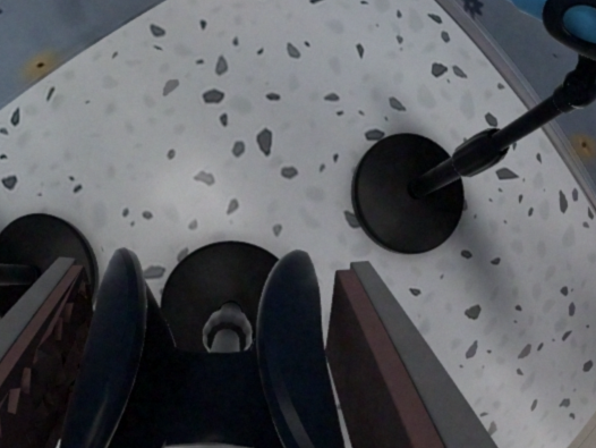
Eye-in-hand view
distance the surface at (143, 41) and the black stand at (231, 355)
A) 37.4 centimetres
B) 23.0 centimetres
A)
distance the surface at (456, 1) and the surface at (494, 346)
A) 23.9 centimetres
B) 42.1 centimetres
B)
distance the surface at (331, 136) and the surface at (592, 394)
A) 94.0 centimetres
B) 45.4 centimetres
B)
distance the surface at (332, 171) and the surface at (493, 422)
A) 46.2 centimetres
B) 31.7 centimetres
B)
